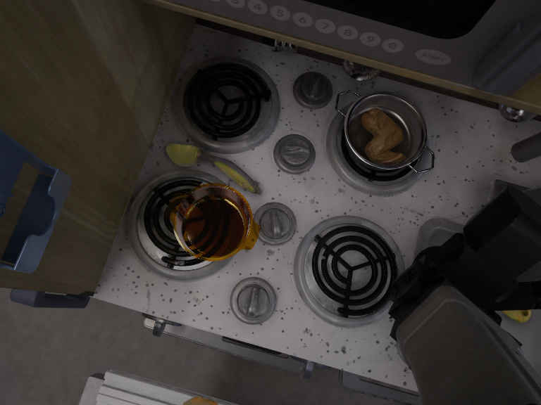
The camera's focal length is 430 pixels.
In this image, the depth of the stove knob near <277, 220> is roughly 0.501 m.
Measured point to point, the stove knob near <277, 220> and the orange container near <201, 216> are 0.089 m apart.
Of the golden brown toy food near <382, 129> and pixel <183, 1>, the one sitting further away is the golden brown toy food near <382, 129>.
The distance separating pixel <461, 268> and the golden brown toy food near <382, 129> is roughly 0.229 m.
